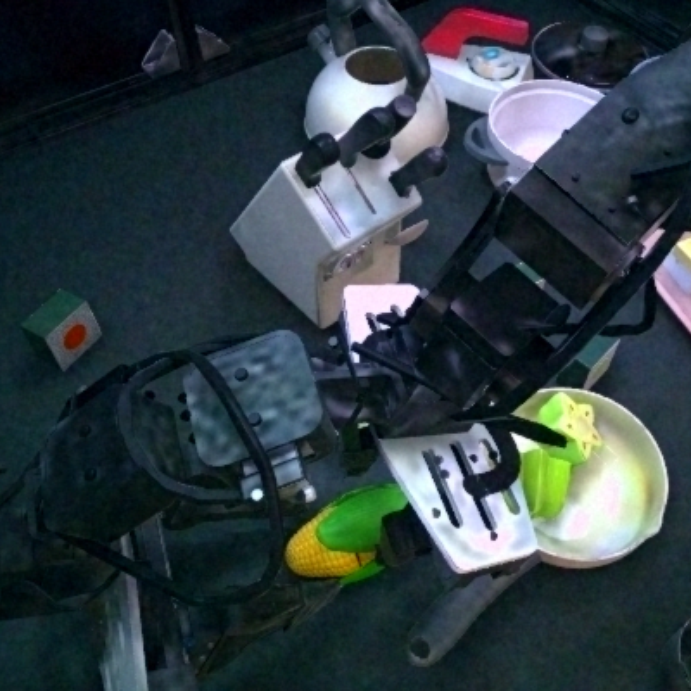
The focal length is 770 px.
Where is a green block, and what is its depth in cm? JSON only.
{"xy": [76, 327], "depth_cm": 50.2}
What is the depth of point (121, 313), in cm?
54.4
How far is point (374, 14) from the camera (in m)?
0.584
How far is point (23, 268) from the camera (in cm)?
56.1
